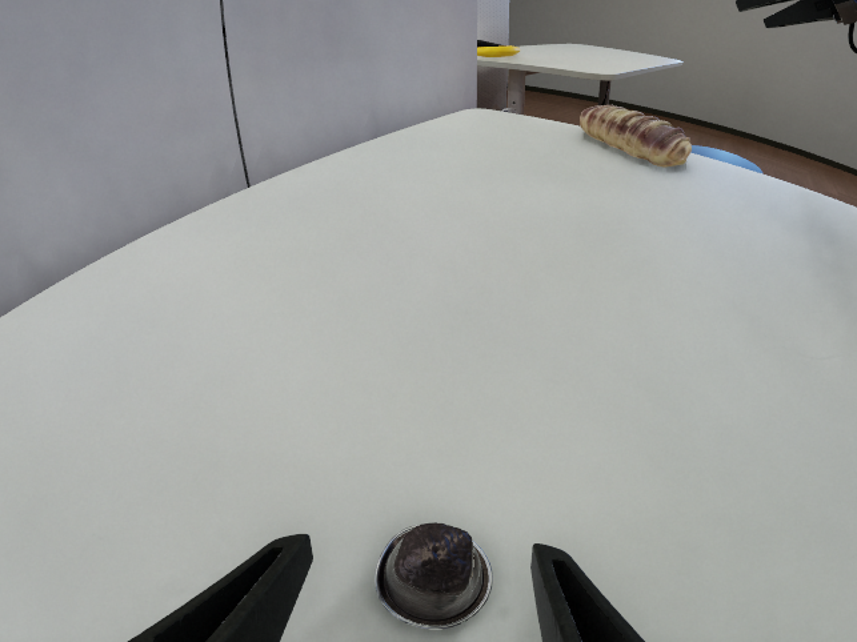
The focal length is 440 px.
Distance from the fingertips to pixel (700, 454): 12.5 cm.
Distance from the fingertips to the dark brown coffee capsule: 0.8 cm.
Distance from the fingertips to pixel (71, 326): 27.7 cm.
